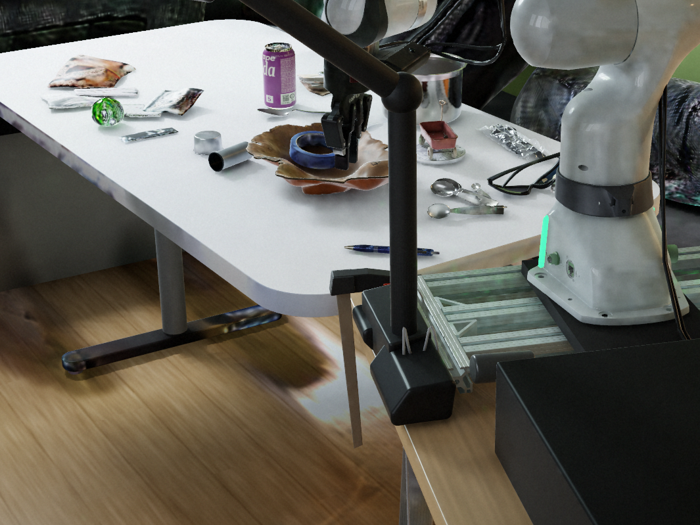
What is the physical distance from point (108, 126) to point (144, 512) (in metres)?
0.772

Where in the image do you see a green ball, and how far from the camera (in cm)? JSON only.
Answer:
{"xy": [112, 110], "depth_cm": 243.3}

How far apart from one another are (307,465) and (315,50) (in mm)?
1501

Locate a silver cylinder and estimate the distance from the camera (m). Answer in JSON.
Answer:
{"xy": [215, 163], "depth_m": 2.233}

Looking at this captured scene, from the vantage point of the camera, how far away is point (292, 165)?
212.3cm

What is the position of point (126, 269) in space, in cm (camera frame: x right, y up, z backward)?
(-63.6, -2.1, -362.9)

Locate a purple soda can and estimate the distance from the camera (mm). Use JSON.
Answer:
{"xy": [273, 53], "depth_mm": 2496}

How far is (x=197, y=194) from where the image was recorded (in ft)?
6.957

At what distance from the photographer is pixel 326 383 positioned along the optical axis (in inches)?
118.89

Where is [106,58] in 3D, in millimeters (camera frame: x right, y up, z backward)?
(-557, 467, -2917)

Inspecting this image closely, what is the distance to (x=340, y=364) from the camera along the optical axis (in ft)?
10.184

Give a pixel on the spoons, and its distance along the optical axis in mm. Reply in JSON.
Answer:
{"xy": [442, 186], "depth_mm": 2112}

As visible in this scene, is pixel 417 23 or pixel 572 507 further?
pixel 417 23

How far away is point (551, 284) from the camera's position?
63.27 inches

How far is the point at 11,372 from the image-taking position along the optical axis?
308.6cm

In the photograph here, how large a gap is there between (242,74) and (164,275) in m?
0.590

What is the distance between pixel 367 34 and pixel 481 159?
1.925 feet

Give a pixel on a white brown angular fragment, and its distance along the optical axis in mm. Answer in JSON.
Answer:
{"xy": [170, 105], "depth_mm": 2521}

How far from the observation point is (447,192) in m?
2.102

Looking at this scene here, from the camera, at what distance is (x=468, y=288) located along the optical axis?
168.6 cm

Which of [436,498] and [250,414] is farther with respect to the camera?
[250,414]

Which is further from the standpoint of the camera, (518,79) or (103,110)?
(518,79)
